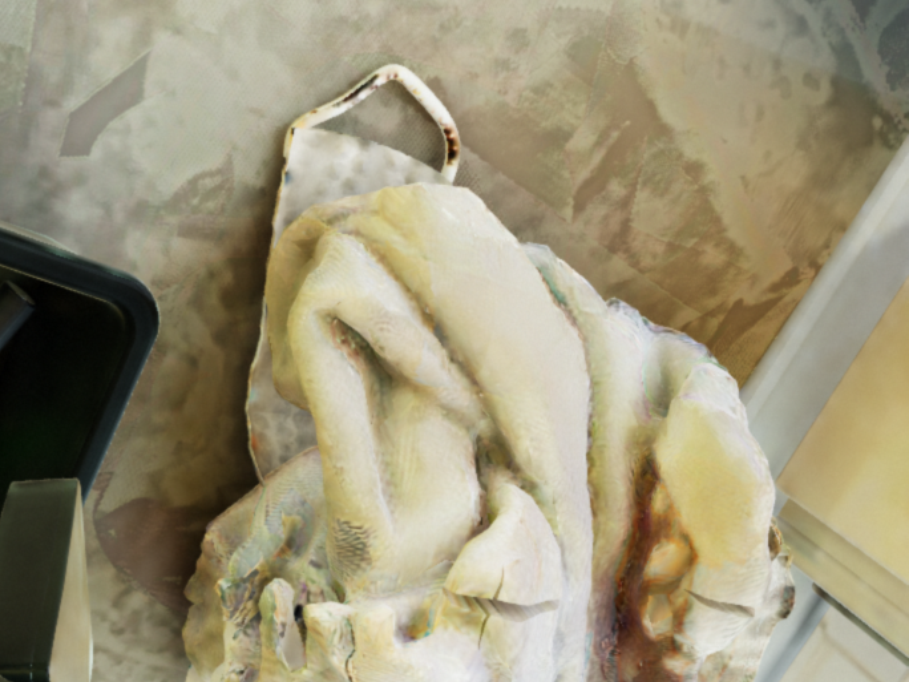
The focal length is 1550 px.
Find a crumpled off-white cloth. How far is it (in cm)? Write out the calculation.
Position in the image: (545, 431)
Endpoints: (244, 408), (743, 408)
Apparent size = 743 − 244 = 499 px
Actual size ≈ 12.5 cm
Depth = focal length × actual size ÷ apparent size = 1550 × 12.5 ÷ 499 = 38.8 cm
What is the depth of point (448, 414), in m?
0.360
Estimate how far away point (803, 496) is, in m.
0.537
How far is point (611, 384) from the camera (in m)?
0.388
